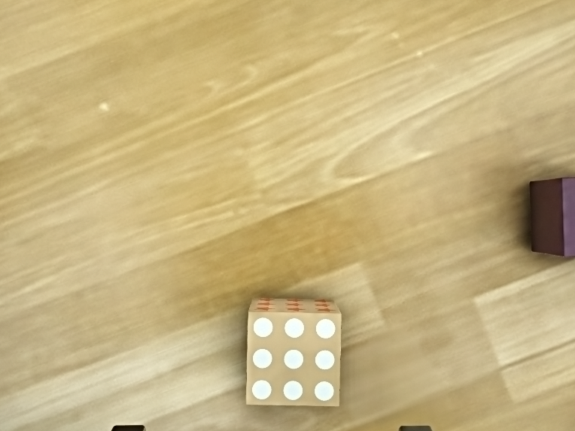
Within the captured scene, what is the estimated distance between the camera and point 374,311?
0.219 meters

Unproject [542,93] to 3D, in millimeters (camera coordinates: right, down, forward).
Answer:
(92, -44, 219)

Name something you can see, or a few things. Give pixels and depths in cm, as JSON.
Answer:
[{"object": "small puzzle cube", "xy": [296, 357], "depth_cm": 18.9}]

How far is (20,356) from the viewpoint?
8.61 inches

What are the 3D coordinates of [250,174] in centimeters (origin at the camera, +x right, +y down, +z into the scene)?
(-1.3, -1.5, 21.9)

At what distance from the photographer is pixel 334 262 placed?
219 millimetres

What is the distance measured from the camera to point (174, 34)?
0.218 m

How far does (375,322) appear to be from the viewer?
0.219 m

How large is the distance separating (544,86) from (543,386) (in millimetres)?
108

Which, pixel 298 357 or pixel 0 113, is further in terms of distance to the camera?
pixel 0 113

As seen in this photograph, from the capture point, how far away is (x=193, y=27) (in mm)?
218

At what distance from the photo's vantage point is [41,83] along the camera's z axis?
218 mm

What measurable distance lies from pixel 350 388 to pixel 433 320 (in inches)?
1.53

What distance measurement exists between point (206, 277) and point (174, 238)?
0.018 m

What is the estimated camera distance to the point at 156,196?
219 millimetres

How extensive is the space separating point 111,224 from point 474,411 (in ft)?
0.484
